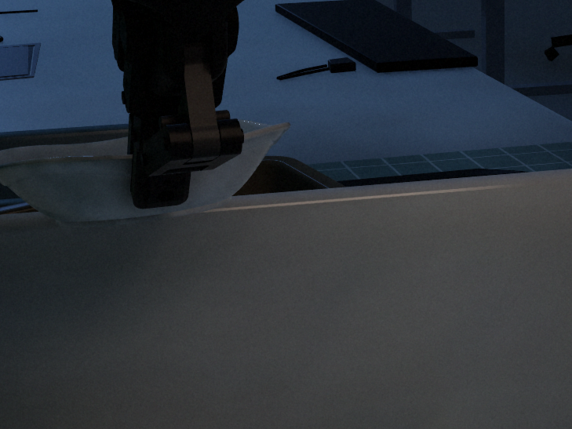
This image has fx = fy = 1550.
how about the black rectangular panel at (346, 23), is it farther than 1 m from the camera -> yes
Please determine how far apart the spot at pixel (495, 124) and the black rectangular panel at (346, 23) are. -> A straight line from the spot at pixel (495, 124) to the black rectangular panel at (346, 23) would be 0.70 m long.
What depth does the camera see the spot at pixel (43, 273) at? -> The spot at pixel (43, 273) appears at a camera distance of 0.75 m.
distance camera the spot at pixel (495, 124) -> The photo places the spot at pixel (495, 124) at a depth of 1.64 m.
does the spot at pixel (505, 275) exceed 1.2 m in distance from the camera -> no
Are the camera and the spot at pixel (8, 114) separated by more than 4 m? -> no
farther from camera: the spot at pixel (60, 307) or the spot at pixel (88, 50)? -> From the camera's viewpoint, the farther of the spot at pixel (60, 307) and the spot at pixel (88, 50) is the spot at pixel (88, 50).
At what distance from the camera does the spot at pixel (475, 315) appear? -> The spot at pixel (475, 315) lies at roughly 0.80 m from the camera.
